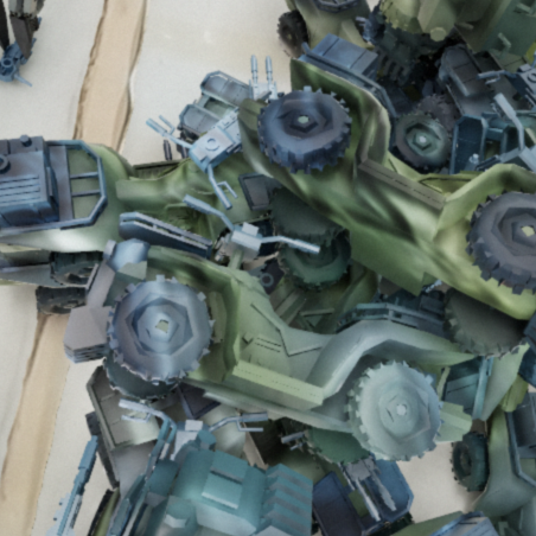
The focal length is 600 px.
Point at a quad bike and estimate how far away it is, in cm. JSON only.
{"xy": [179, 308], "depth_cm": 25.8}
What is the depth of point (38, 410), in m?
0.432
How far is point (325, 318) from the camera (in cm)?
36.4
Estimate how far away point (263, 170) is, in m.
0.338
